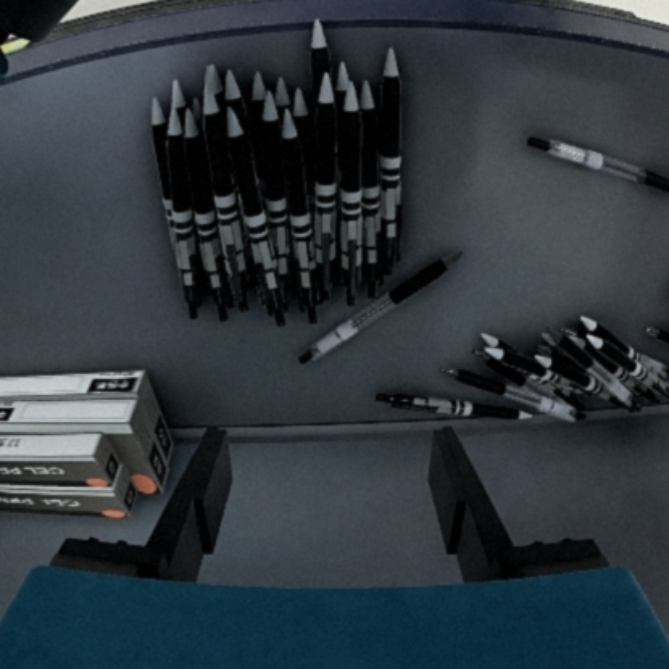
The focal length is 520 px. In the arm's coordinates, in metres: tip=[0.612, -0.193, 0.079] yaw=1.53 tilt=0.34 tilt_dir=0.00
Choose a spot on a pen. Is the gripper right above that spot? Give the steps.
Pen: at (658, 179)
Spot straight below the gripper: (327, 243)
Error right in the picture ≈ 0.211 m
Error up in the picture ≈ 0.051 m
Picture right, in the arm's axes = (cos(yaw), sin(yaw)) = (cos(1.53), sin(1.53)) = (0.041, 0.999)
Picture up, in the arm's axes = (-sin(yaw), cos(yaw)) = (-0.999, 0.041)
Move = error right × picture right + error up × picture up = 0.211 × (0.041, 0.999) + 0.051 × (-0.999, 0.041) = (-0.042, 0.213) m
New position = tip + move = (0.612, -0.193) + (-0.042, 0.213) = (0.570, 0.020) m
Length of the move = √((-0.042)² + 0.213²) = 0.217 m
Lined up (within 0.02 m)? 0.217 ≥ 0.02, so no
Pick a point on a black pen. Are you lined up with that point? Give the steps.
Black pen: at (627, 365)
Spot straight below the gripper: (327, 243)
Error right in the picture ≈ 0.231 m
Error up in the picture ≈ -0.093 m
Picture right, in the arm's axes = (cos(yaw), sin(yaw)) = (cos(1.53), sin(1.53)) = (0.041, 0.999)
Picture up, in the arm's axes = (-sin(yaw), cos(yaw)) = (-0.999, 0.041)
Move = error right × picture right + error up × picture up = 0.231 × (0.041, 0.999) + (-0.093) × (-0.999, 0.041) = (0.102, 0.227) m
New position = tip + move = (0.612, -0.193) + (0.102, 0.227) = (0.714, 0.034) m
Length of the move = √(0.102² + 0.227²) = 0.249 m
Lined up (within 0.02 m)? 0.249 ≥ 0.02, so no
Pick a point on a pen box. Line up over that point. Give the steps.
Pen box: at (2, 416)
Spot straight below the gripper: (327, 243)
Error right in the picture ≈ -0.264 m
Error up in the picture ≈ -0.130 m
Picture right, in the arm's axes = (cos(yaw), sin(yaw)) = (cos(1.53), sin(1.53)) = (0.041, 0.999)
Picture up, in the arm's axes = (-sin(yaw), cos(yaw)) = (-0.999, 0.041)
Move = error right × picture right + error up × picture up = -0.264 × (0.041, 0.999) + (-0.130) × (-0.999, 0.041) = (0.119, -0.269) m
New position = tip + move = (0.612, -0.193) + (0.119, -0.269) = (0.731, -0.462) m
Length of the move = √(0.119² + (-0.269)²) = 0.294 m
Already lined up (within 0.02 m)? 0.294 ≥ 0.02, so no
